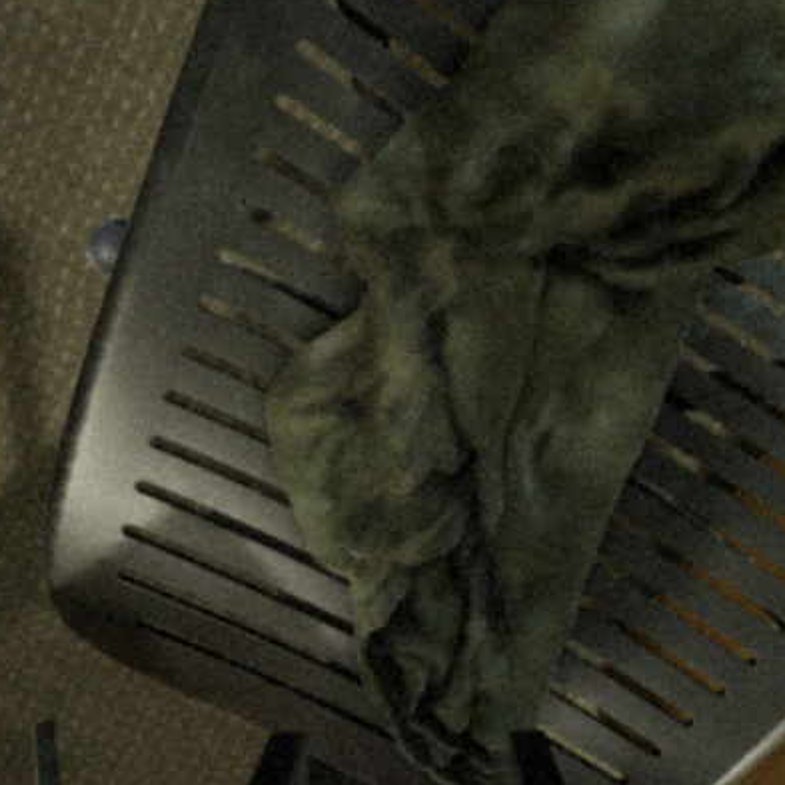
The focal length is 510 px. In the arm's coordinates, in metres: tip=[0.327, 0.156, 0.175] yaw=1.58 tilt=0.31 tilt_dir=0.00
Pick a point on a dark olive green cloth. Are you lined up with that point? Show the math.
Dark olive green cloth: at (668, 120)
Going straight down, the gripper lands at: (416, 461)
Offset right in the image ~ 0.113 m
Offset up in the image ~ 0.161 m
Image right, in the arm's axes = (cos(yaw), sin(yaw)) = (cos(1.58), sin(1.58)) = (-0.009, 1.000)
Image up, in the arm's axes = (-sin(yaw), cos(yaw)) = (-1.000, -0.009)
Move = offset right * image right + offset up * image up = 0.113 * (-0.009, 1.000) + 0.161 * (-1.000, -0.009) = (-0.162, 0.112) m
Target = tip + move = (0.327, 0.156) + (-0.162, 0.112) = (0.165, 0.268) m
Distance to move = sqrt((-0.162)**2 + 0.112**2) = 0.197 m
Lined up (within 0.02 m)? 0.197 >= 0.02, so no
